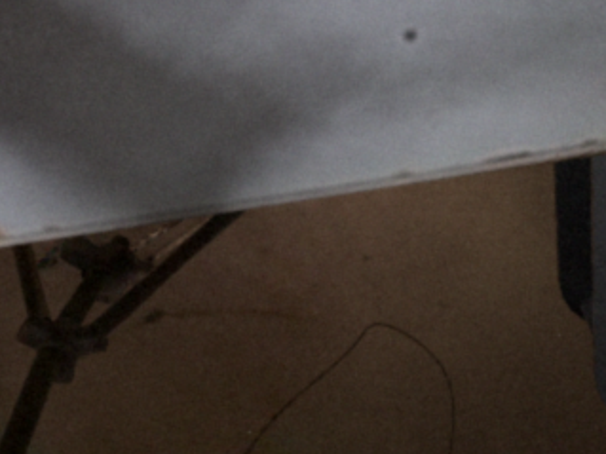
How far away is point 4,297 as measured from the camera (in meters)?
1.27

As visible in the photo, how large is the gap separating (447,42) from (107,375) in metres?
1.21

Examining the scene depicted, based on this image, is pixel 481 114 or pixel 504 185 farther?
pixel 504 185

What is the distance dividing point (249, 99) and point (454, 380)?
1.17 m

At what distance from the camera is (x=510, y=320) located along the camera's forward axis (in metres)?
1.28

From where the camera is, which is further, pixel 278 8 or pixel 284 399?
pixel 284 399

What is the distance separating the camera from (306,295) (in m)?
1.26

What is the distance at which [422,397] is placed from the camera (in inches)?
53.74

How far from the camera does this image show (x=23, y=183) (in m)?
0.24

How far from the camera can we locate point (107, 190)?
0.807 feet

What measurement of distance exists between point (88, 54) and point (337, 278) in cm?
102.7

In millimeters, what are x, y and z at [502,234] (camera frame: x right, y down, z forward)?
(271, 10, 1193)

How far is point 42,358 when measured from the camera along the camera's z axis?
2.275ft

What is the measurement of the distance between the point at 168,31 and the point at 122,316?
1.786ft

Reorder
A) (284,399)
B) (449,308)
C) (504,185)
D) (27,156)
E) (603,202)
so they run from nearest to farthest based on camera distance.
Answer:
(27,156) < (603,202) < (504,185) < (449,308) < (284,399)

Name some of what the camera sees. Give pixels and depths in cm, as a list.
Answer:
- dark stand [105, 285]: 81.1 cm

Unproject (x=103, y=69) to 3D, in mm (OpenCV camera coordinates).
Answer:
(-51, -40, 226)

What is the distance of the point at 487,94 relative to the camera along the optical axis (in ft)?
0.75
